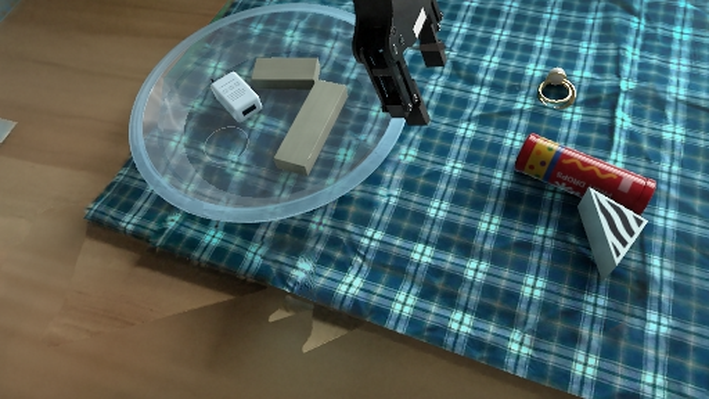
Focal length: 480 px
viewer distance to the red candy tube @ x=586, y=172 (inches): 13.0
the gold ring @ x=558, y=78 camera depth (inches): 15.7
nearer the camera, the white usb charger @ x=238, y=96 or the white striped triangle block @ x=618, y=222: white striped triangle block
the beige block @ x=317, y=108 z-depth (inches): 15.8
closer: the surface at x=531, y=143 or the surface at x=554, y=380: surface at x=554, y=380
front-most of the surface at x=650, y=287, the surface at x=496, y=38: surface at x=650, y=287
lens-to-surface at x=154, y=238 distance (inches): 14.6
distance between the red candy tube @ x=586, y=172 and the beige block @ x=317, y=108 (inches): 8.3
